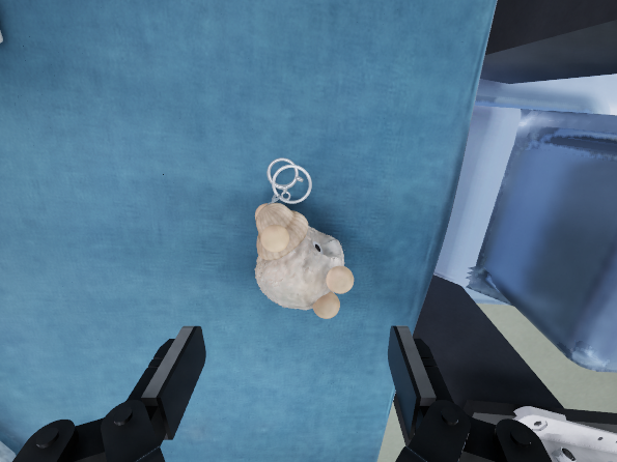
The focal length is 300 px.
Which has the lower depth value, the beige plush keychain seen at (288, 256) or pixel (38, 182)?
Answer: The beige plush keychain seen at (288, 256) is closer to the camera.
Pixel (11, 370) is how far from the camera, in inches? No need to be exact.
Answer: 12 in or so.
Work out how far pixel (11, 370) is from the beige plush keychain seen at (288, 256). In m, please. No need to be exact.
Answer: Around 0.31 m, point to point.
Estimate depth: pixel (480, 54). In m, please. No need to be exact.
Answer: 0.19 m, roughly.
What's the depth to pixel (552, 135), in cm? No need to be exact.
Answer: It's roughly 32 cm from the lens.
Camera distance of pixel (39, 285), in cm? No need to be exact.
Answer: It's about 26 cm away.
